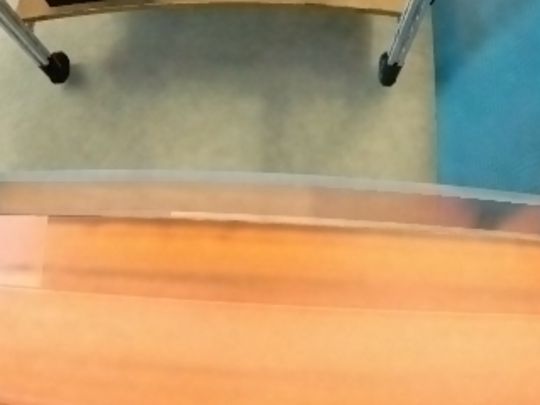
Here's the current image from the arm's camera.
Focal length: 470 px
- How far does the surface at (x=166, y=19) lie from the point of view of this shot?
[A] 1630 millimeters
[B] 345 millimeters
[C] 750 millimeters
[D] 159 millimeters
- C
- How far does the surface at (x=99, y=378) lie from the point of view of this shot?
[A] 47 millimeters
[B] 220 millimeters
[C] 102 millimeters
[D] 475 millimeters
- C
- How far does the surface at (x=381, y=263) lie from the point of view of this shot?
[A] 42 millimeters
[B] 106 millimeters
[C] 27 millimeters
[D] 67 millimeters
- B
- How far does the surface at (x=308, y=66) lie from the point of view of this shot?
[A] 2247 millimeters
[B] 405 millimeters
[C] 1269 millimeters
[D] 717 millimeters
- D
- How far does the surface at (x=187, y=329) lie from the point of view of this shot?
[A] 160 millimeters
[B] 104 millimeters
[C] 44 millimeters
[D] 68 millimeters
- B
- How far does the surface at (x=451, y=322) lie from the point of view of this shot?
[A] 285 millimeters
[B] 102 millimeters
[C] 61 millimeters
[D] 170 millimeters
- B
